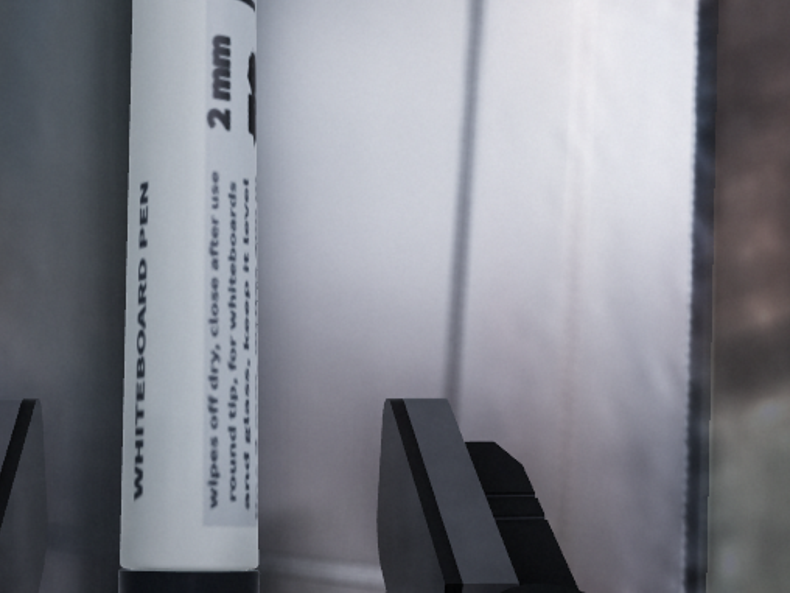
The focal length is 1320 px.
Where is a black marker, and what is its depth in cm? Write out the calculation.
Position in the image: (213, 38)
Edge pixels: (127, 208), (256, 208)
Size in the image = 256 - 127 = 129 px
Real size: about 1.7 cm
Distance from the camera = focal length * real size / size in the image = 1320 * 1.7 / 129 = 17.4 cm
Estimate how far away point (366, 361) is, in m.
0.180
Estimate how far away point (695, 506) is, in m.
0.175
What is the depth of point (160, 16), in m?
0.173
